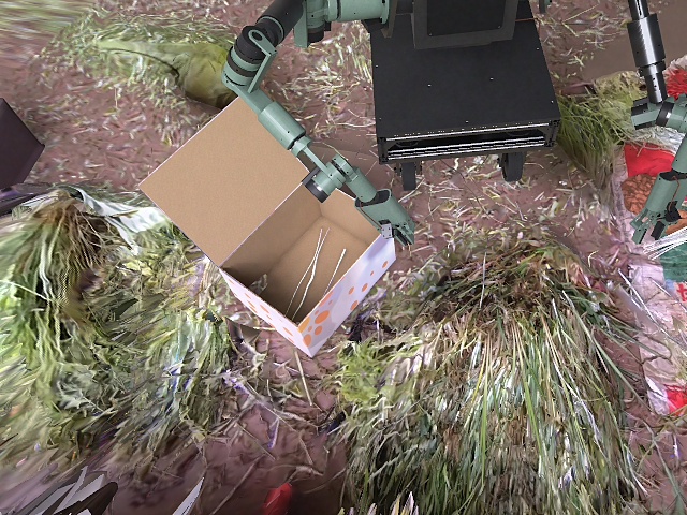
Q: How far is the open cardboard box at (219,208) from me, looking through this camera, in centimetres? A rough figure will do. Reply in plain English.
A: The open cardboard box at (219,208) is at a depth of 175 centimetres.
Q: How far is pixel (655,262) from me, looking through this camera, in centimetres? A rough figure will do. Reply in plain English.
A: Pixel (655,262) is at a depth of 182 centimetres.
Q: How far is pixel (69,336) from me, looking through this camera, in centimetres? A rough figure will do. Reply in plain English.
A: Pixel (69,336) is at a depth of 170 centimetres.
